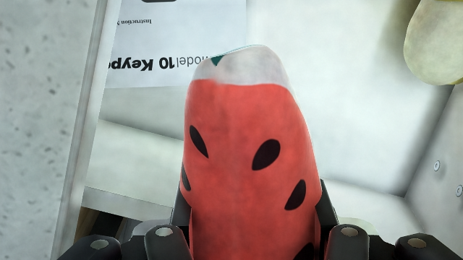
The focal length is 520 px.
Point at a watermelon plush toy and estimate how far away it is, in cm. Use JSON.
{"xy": [250, 113], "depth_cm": 15.0}
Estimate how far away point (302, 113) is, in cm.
17.4
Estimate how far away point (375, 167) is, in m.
0.370
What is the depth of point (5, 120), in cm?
19.1
